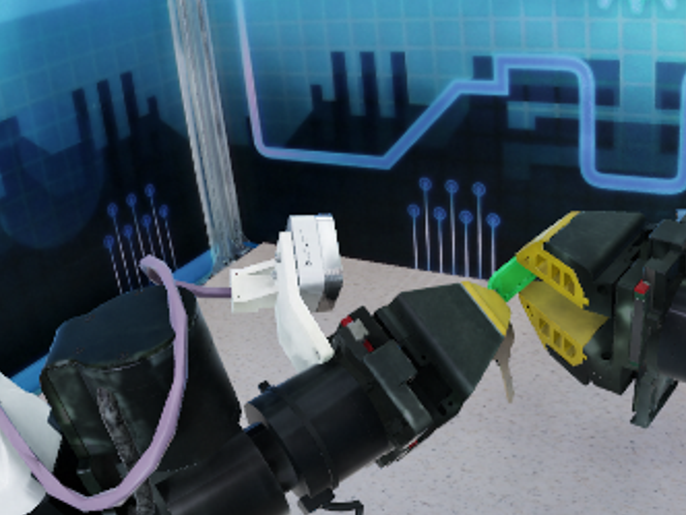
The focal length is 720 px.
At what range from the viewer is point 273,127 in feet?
3.281

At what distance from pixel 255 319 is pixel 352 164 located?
24.4 cm

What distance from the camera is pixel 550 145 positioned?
2.646ft

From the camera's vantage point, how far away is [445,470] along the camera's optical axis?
625 mm

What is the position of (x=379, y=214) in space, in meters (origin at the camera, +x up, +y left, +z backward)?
(0.058, -0.049, -0.971)

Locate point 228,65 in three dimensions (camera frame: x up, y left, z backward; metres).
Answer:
(0.272, 0.164, -0.995)

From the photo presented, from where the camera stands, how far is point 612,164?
0.777m

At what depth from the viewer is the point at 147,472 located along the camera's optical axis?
239mm

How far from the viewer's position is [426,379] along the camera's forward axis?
343 mm

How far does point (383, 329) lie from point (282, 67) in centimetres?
67.5

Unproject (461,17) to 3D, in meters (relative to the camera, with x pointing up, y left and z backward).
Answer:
(0.274, -0.139, -0.793)

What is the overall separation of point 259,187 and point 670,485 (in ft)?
2.333

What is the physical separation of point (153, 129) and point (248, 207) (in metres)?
0.197

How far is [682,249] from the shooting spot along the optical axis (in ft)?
1.015

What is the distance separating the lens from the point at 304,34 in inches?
35.79

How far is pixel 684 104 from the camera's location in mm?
705
